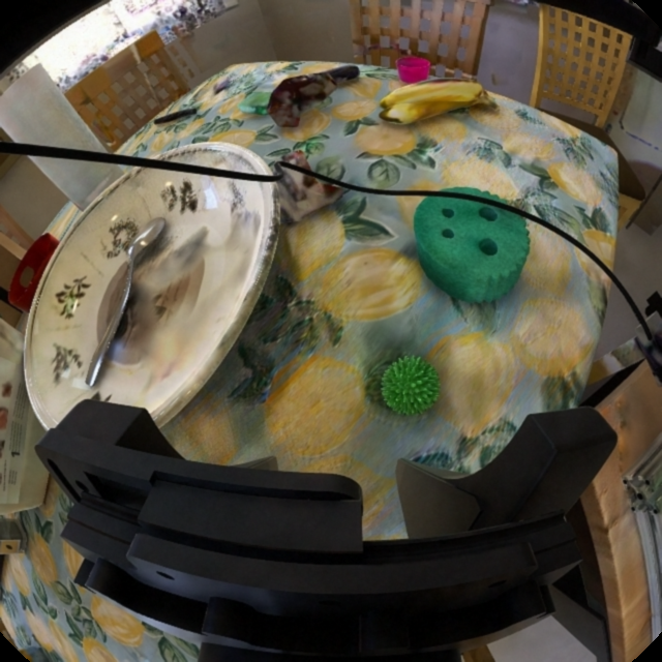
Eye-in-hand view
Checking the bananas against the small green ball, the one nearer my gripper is the small green ball.
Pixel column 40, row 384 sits 304 mm from the gripper's fingertips.
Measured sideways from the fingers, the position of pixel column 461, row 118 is 165 mm right.
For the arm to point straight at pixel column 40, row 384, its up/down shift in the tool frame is 12 mm down.
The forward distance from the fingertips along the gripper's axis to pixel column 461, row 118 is 317 mm.
